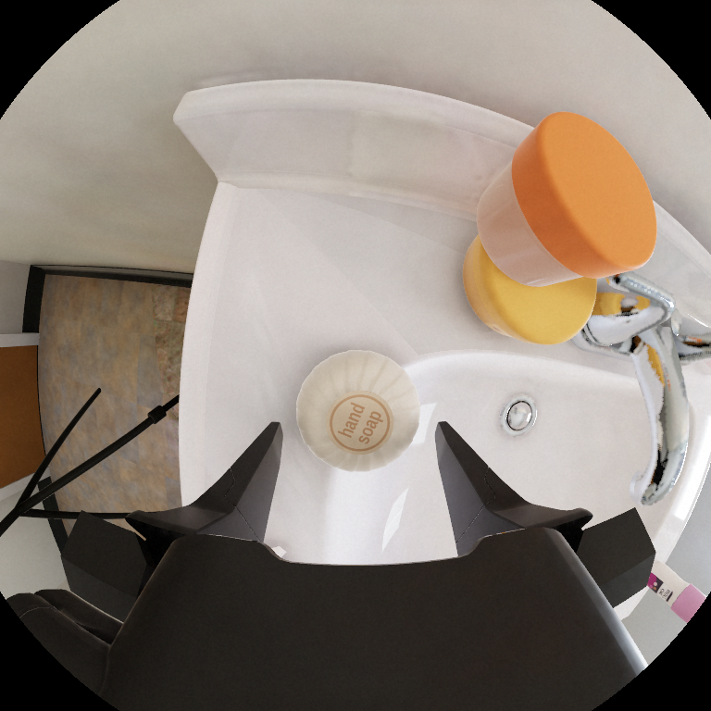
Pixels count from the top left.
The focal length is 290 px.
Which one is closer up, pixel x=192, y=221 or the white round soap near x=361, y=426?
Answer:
the white round soap near x=361, y=426
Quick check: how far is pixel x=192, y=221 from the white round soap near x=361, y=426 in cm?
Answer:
35.8 centimeters
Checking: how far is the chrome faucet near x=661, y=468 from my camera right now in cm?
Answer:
9.5 centimeters
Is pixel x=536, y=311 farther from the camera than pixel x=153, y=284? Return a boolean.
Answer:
false
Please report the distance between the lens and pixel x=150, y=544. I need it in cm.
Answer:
6.4 centimeters
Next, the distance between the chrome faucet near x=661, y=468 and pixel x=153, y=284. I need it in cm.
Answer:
139.9 centimeters
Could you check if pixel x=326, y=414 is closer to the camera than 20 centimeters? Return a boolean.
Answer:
true
